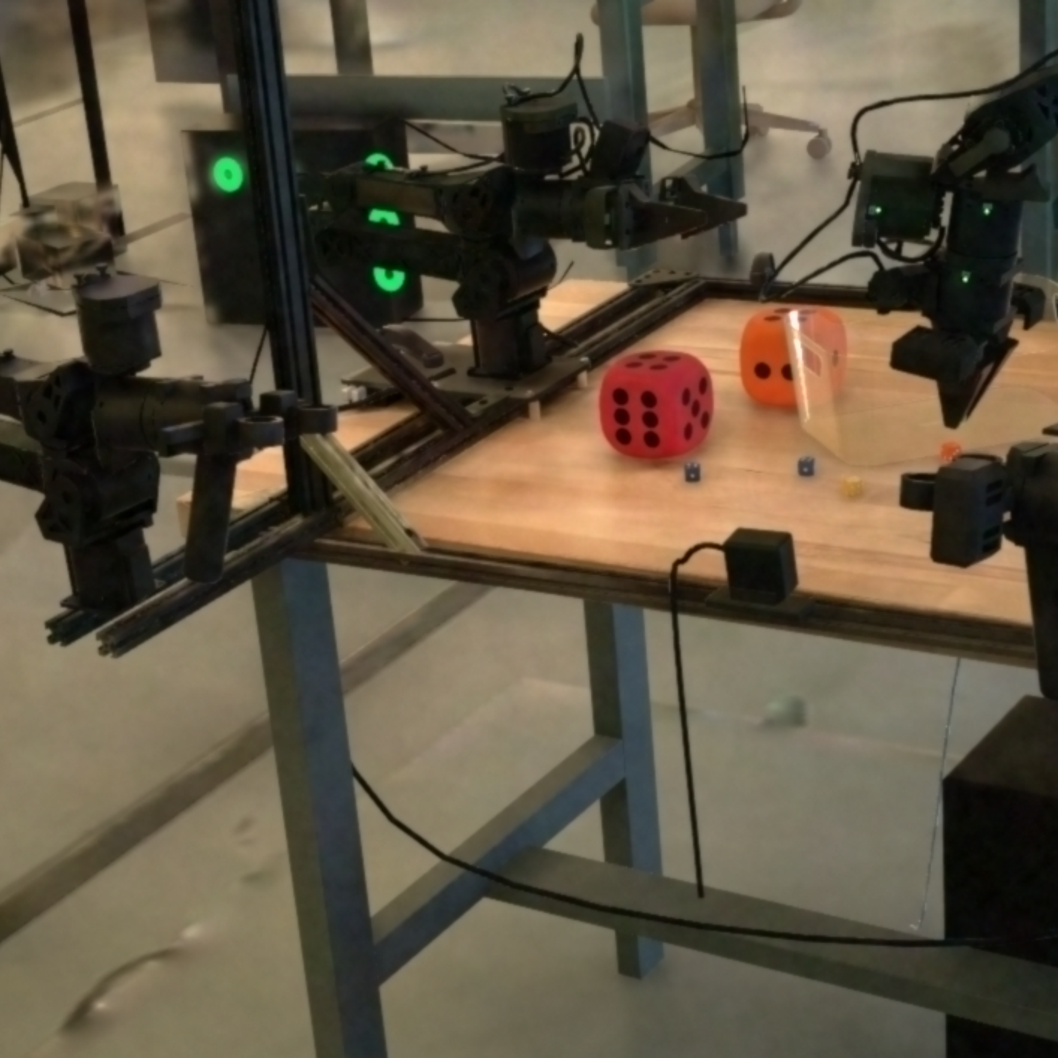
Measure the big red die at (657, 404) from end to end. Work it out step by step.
Actual size ~ 10.8 cm
Edge pixels: (598, 404), (713, 404)
Size in pixels = 713 - 598 = 115 px
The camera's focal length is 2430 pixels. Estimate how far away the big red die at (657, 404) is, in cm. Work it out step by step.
Depth = focal length * actual size / size in pixels = 2430 * 10.8 / 115 = 228.2 cm
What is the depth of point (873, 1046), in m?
2.795
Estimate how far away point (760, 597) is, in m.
1.872
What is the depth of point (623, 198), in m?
2.176
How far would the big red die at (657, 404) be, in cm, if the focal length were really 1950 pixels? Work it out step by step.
Depth = focal length * actual size / size in pixels = 1950 * 10.8 / 115 = 183.1 cm
